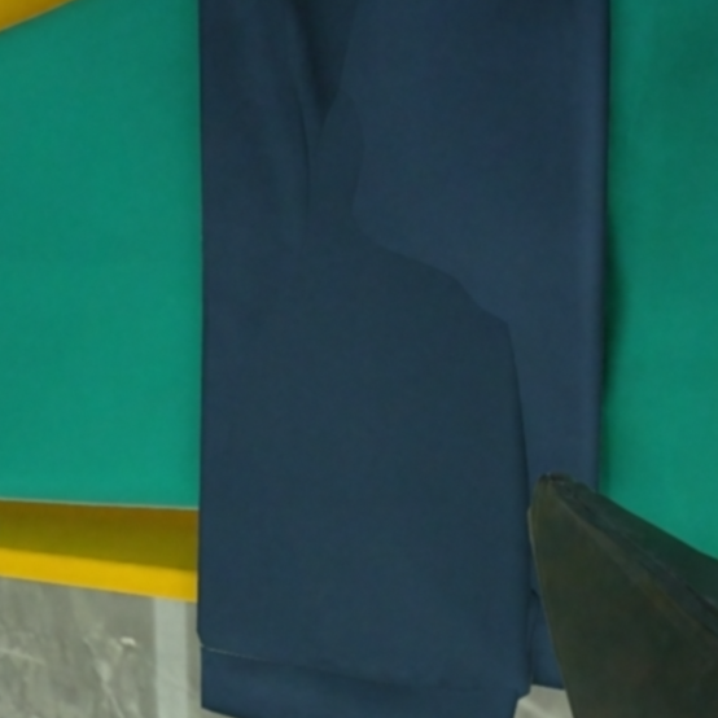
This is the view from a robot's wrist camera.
Q: Length of the straight line joining pixel 624,108 and the dark blue folded jeans seen at 382,600?
A. 337 mm
B. 74 mm
C. 158 mm
D. 720 mm
A: C. 158 mm
Q: 170 mm — is pixel 315,455 closer than that to the camera?
A. No
B. Yes
A: A. No
Q: Can you tell how far the dark blue folded jeans seen at 382,600 is from the camera?
A. 493 mm
B. 292 mm
A: B. 292 mm
Q: Is the separation between pixel 456,27 and the camera under 500 mm?
A. No
B. Yes
A: B. Yes
Q: From the camera's point of view, which is nearer: pixel 68,331 or pixel 380,602?
A. pixel 380,602
B. pixel 68,331
A: A. pixel 380,602
Q: What's farther from the viewpoint: pixel 153,176 or pixel 513,630?
A. pixel 513,630
B. pixel 153,176
A: B. pixel 153,176
